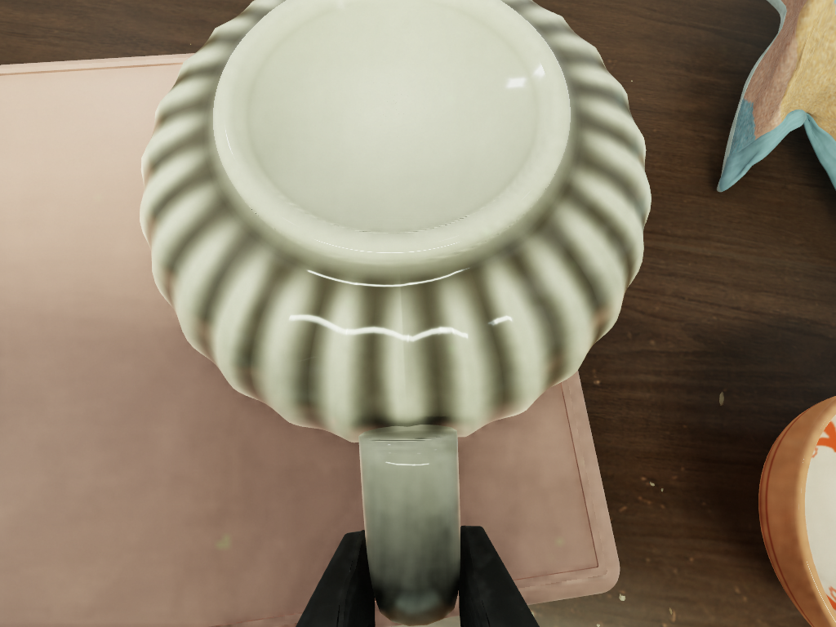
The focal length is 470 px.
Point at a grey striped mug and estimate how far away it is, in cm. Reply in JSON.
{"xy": [418, 201], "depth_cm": 6.9}
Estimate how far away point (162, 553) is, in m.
0.124
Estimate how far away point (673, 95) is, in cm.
27.6
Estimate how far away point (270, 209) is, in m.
0.066
